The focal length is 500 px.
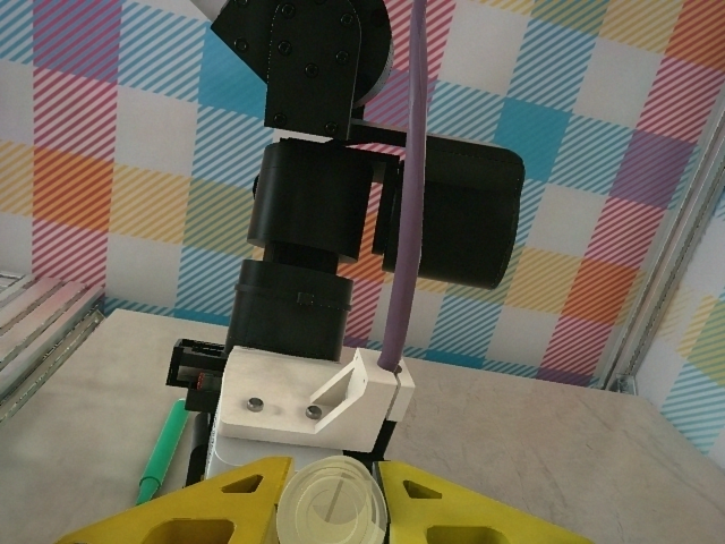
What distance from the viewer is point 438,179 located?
0.230m

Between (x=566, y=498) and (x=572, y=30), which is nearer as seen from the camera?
(x=566, y=498)

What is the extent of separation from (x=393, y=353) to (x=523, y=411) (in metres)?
0.475

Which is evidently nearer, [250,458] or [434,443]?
[250,458]

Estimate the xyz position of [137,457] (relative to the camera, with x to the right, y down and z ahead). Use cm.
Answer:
(-17.6, 14.5, 39.1)

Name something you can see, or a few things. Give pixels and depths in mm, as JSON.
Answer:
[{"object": "green marker", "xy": [169, 435], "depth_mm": 399}]

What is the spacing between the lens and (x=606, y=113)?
61.7 centimetres

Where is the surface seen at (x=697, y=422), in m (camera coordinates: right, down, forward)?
(0.407, 0.183, 0.608)

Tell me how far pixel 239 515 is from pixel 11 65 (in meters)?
0.656

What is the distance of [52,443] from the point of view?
385 millimetres

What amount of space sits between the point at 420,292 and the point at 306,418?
1.719ft

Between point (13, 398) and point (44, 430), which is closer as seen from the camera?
point (44, 430)

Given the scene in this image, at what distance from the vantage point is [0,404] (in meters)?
0.440

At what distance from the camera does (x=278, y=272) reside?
22.5 centimetres

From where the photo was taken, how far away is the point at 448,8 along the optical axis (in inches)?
22.08

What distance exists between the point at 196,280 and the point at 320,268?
17.96 inches

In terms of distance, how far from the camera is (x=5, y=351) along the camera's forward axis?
477mm

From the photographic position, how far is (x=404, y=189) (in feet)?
0.501
